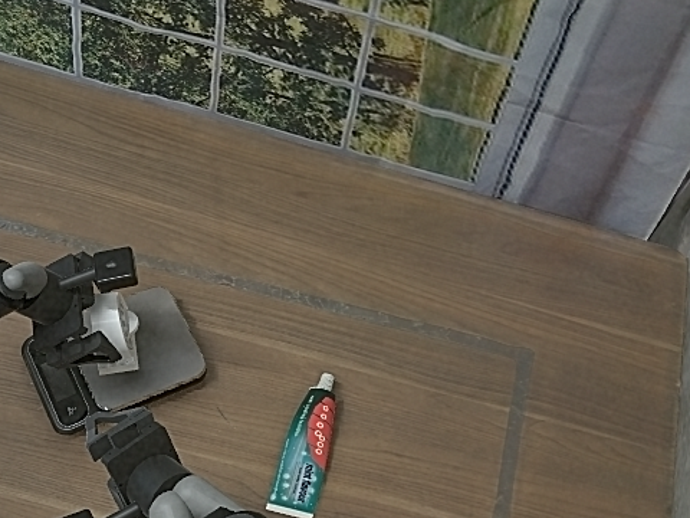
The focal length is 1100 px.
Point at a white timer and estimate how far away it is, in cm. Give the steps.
Position in the image: (111, 324)
Edges: (110, 292), (122, 372)
Span in pixels = sqrt((122 - 110)**2 + (372 - 292)**2) = 81 px
Physical span ~ 10.1 cm
Distance from the camera = focal length * physical span / span in pixels = 1100 * 10.1 / 81 = 137.2 cm
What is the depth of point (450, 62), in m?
1.490
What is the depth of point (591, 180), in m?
1.636
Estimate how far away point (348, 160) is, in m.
1.679
